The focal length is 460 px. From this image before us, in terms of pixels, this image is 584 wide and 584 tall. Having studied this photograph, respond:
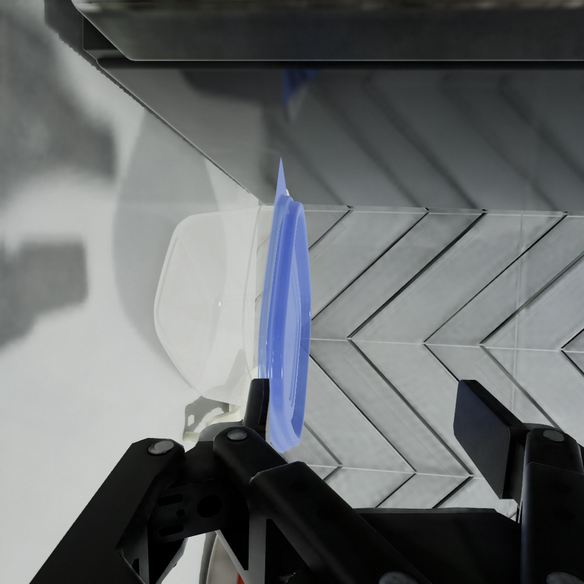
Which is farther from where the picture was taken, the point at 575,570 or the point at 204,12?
the point at 204,12

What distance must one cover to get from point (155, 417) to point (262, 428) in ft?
0.493

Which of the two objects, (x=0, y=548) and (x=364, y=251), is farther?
(x=364, y=251)

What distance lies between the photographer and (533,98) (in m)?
0.164

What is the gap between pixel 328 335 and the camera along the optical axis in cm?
53.6

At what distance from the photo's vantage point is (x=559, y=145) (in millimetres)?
222

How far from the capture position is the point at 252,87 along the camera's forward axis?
16.5cm

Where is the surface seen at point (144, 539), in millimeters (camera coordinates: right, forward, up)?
(-29, 90, -48)

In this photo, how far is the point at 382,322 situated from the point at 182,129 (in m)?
0.363

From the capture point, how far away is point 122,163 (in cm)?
20.4

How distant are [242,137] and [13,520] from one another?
18.4cm

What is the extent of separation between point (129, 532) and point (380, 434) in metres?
0.484

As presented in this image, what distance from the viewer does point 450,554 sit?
81 mm

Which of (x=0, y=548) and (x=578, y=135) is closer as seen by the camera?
(x=0, y=548)

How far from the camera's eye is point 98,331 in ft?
0.620

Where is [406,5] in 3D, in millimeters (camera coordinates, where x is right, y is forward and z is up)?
(27, 110, 68)

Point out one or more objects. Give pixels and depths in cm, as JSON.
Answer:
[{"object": "blue plastic lid", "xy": [276, 319], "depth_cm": 18.5}]

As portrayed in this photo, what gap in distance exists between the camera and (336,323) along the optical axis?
535mm
